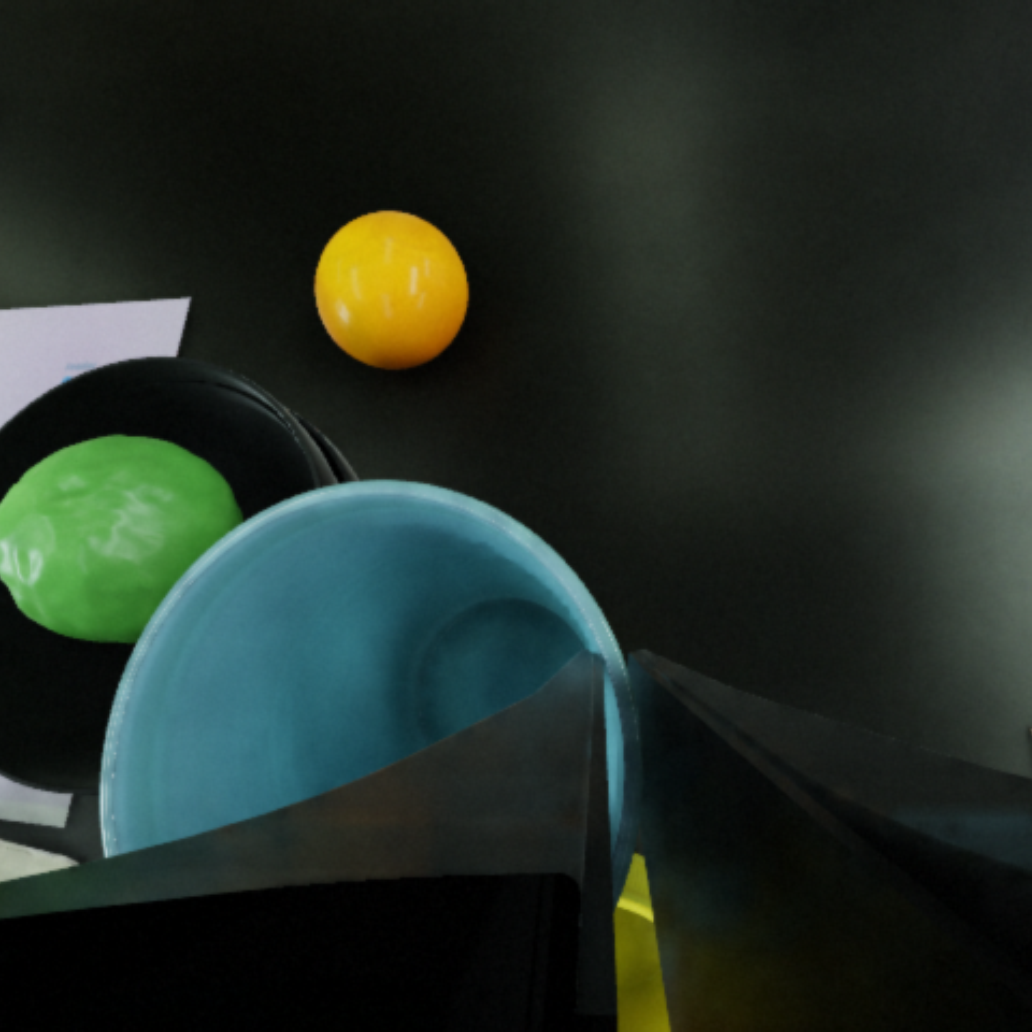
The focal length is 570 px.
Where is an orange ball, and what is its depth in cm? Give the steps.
Position in the image: (403, 304)
Endpoints: (392, 210), (392, 369)
Apparent size = 369 - 210 = 159 px
Physical size: about 7.6 cm
Depth = focal length * physical size / apparent size = 570 * 7.6 / 159 = 27.2 cm
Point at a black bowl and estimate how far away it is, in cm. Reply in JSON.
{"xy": [235, 394], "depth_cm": 24.2}
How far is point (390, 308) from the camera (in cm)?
27.2
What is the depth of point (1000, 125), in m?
0.307
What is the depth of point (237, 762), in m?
0.101
